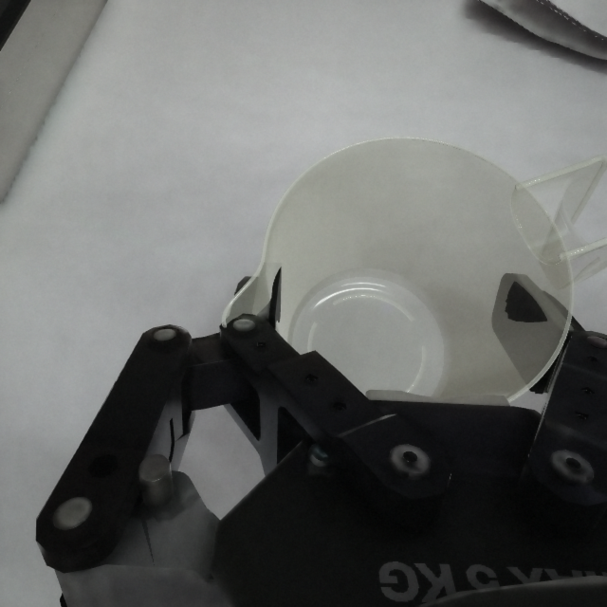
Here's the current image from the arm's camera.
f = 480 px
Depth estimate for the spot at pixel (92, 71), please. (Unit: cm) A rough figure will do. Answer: 30 centimeters
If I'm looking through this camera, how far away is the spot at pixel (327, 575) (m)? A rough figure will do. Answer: 0.07 meters
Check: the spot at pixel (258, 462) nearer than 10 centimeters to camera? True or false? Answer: false
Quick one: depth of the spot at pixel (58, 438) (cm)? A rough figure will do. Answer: 22 centimeters
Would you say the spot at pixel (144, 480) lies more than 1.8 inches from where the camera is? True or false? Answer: true
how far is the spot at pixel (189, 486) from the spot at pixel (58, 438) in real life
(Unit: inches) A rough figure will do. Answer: 7 inches
